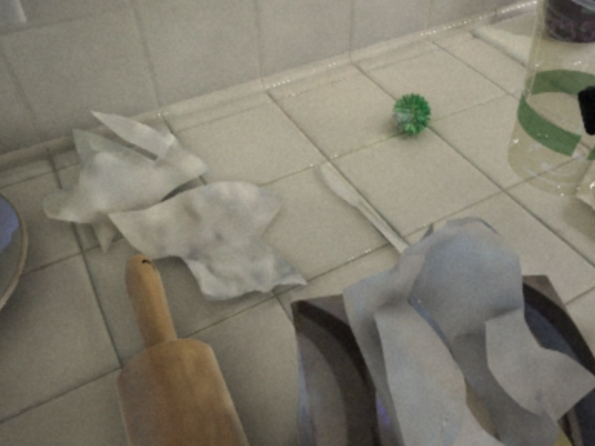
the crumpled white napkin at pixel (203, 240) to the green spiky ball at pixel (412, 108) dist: 0.230 meters
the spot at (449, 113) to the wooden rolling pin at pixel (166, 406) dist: 0.401 meters
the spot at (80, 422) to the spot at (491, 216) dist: 0.335 meters
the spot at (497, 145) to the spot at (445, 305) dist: 0.374 meters
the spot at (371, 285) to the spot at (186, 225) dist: 0.280 meters
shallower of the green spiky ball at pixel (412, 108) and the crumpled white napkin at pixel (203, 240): The crumpled white napkin
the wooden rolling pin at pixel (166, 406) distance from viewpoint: 0.268 meters
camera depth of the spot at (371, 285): 0.157 meters
